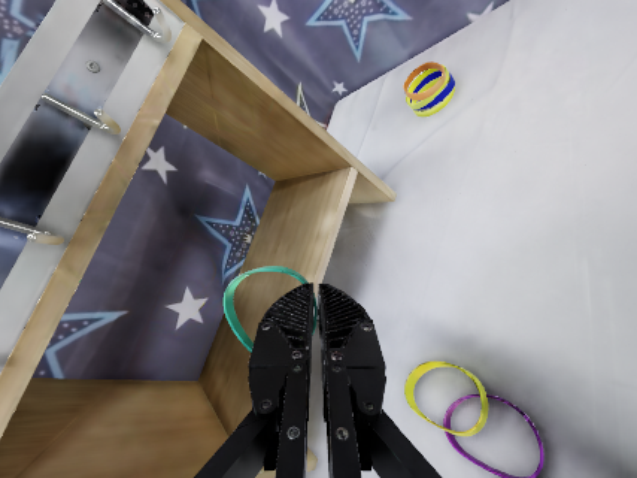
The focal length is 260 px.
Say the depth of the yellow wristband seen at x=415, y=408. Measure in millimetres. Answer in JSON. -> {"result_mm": 264}
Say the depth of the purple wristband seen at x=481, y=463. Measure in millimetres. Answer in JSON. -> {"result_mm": 224}
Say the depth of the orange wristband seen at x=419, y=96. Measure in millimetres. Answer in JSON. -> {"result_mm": 389}
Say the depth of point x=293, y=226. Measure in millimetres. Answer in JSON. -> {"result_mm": 388}
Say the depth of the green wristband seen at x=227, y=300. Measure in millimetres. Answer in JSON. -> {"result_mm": 186}
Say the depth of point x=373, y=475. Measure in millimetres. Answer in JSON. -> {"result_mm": 287}
